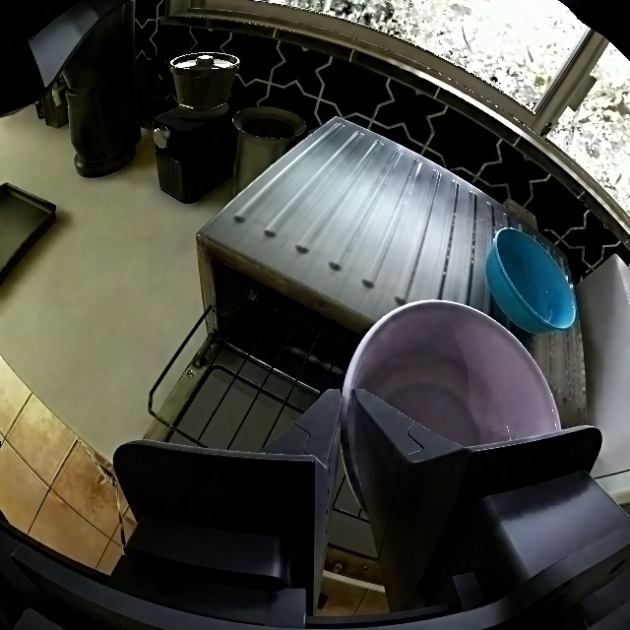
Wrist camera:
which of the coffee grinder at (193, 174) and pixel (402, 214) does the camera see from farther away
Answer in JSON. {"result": "coffee grinder at (193, 174)"}
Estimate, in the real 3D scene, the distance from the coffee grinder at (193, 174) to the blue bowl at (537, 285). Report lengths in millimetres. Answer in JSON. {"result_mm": 569}
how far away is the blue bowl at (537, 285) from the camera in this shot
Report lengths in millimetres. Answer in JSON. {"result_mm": 287}
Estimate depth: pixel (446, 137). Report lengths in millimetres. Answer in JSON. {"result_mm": 451}
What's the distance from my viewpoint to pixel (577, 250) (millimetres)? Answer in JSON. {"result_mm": 469}
